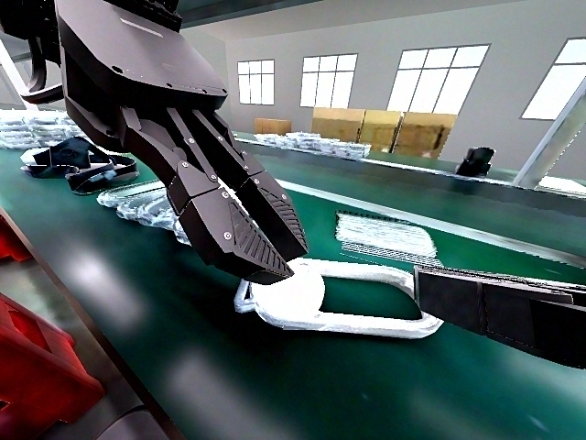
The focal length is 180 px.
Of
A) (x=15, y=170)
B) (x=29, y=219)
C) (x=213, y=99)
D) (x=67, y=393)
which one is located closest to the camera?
(x=213, y=99)

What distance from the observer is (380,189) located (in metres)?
0.446

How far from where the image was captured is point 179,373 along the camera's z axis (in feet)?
0.361

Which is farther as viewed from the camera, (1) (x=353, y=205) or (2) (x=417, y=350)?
(1) (x=353, y=205)

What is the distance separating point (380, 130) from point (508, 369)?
118.8 cm

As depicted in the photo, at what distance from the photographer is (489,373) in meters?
0.121

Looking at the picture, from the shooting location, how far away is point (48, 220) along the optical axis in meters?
0.237

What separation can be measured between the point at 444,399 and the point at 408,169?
2.271 ft

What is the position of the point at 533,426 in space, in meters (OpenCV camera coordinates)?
(0.134, 0.115, 0.100)

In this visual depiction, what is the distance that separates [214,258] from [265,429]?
9.1 centimetres

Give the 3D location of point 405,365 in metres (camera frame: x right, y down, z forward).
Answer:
(0.076, 0.098, 0.122)

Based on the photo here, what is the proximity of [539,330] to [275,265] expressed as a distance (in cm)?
11.5

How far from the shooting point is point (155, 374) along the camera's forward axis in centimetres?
10.9

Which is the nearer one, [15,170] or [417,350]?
[417,350]

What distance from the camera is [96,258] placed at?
18.6 centimetres

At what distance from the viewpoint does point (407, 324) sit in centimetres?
13.2

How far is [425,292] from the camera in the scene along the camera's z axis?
11.4 centimetres
